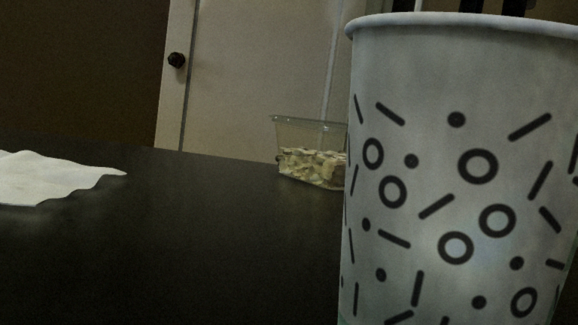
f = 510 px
What distance separates point (27, 139) from the camera?
(1) 0.596 m (2) 1.073 m (3) 0.331 m (4) 1.930 m
1
Say which is more distant from the camera: point (486, 5) or point (538, 28).
(1) point (538, 28) (2) point (486, 5)
2
What is the distance between the camera and point (184, 53)?
(1) 3.519 m (2) 2.158 m (3) 9.358 m (4) 5.739 m
2
What's the camera depth reading for point (196, 129)?
(1) 1.566 m (2) 1.109 m (3) 2.213 m
3
what is distance of point (28, 147) to the camera
(1) 1.979 m (2) 0.539 m (3) 1.033 m
2
What distance separates point (181, 280) from the camera?
(1) 0.117 m (2) 0.233 m
2
Estimate how far point (27, 139) lies from point (538, 28) in the physical scene.
(1) 1.024 m (2) 0.600 m (3) 0.351 m (4) 1.748 m
2
